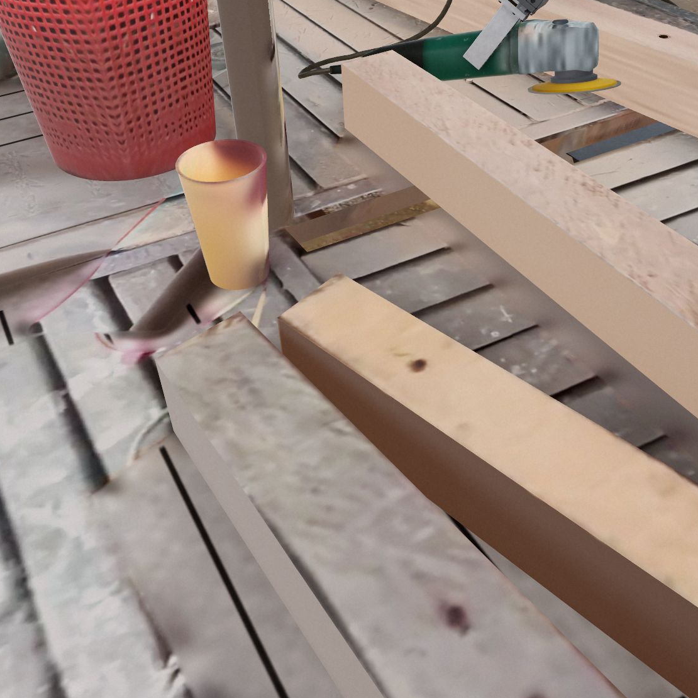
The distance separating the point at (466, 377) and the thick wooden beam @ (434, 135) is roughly 36.0 cm.
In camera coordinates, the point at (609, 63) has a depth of 104.1 cm.
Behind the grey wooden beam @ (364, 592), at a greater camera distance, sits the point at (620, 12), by 61.0 cm.
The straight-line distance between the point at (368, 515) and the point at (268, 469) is 7.2 cm.
